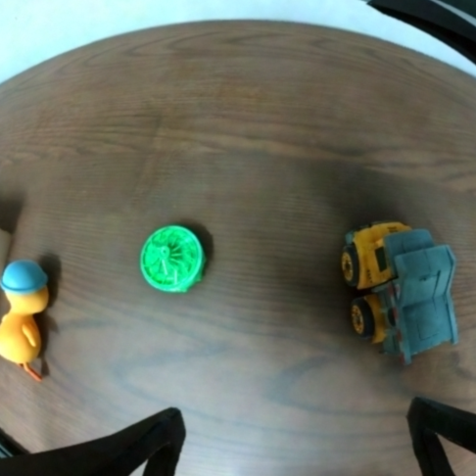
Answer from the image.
(1) How far does the arm still need to advance before the fingertips are even with the green round toy located at (173, 252)?
[1] 106mm
[2] 62mm
Solution: [1]
(2) From the wrist camera view, is the green round toy located at (173, 252) on the gripper's left side?
[1] Yes
[2] No
Solution: [1]
(3) The gripper should point straight at pixel (353, 283). How far must it move in each in-plane direction?
[1] right by 50mm and down by 25mm
[2] left by 50mm and down by 25mm
[3] right by 50mm and up by 25mm
[4] left by 50mm and up by 25mm
Solution: [3]
(4) What is the distance that the fingertips are from the yellow duck toy located at (18, 349)?
[1] 501mm
[2] 253mm
[3] 356mm
Solution: [2]
(5) Would lining up on pixel (261, 306) mean heading right?
[1] Yes
[2] No
Solution: [2]
(6) distance gripper fingertips→pixel (85, 137)?
[1] 368mm
[2] 191mm
[3] 711mm
Solution: [1]
